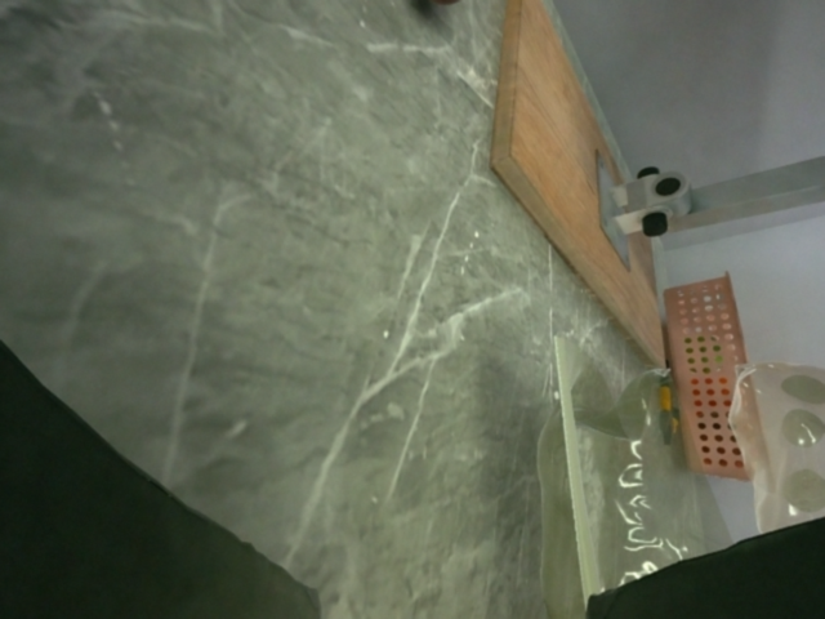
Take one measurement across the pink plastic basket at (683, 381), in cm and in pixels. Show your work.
Actual size ≈ 26.8 cm
Edges: (699, 281), (727, 478)
Size in the image = √((727 - 699)² + (478 - 281)²) = 199 px
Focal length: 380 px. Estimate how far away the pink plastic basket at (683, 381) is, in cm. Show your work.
Distance = focal length · actual size / size in the image = 380 · 26.8 / 199 = 51.2 cm
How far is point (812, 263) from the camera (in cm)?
66.4
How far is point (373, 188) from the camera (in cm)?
15.3
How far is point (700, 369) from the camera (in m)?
0.523
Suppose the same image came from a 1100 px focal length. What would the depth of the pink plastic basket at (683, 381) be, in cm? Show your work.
Distance = focal length · actual size / size in the image = 1100 · 26.8 / 199 = 148.1 cm
